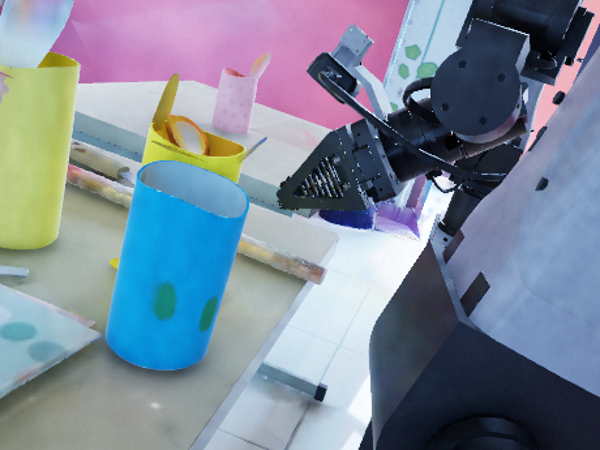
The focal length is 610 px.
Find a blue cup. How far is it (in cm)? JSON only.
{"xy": [189, 223], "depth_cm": 33.9}
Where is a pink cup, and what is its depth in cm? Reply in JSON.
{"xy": [232, 84], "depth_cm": 102.8}
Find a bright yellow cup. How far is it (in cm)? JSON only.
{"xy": [226, 162], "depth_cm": 40.5}
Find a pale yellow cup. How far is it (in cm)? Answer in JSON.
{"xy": [4, 187], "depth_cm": 43.9}
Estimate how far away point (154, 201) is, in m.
0.338
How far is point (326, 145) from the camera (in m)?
0.479
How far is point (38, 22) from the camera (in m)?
0.399
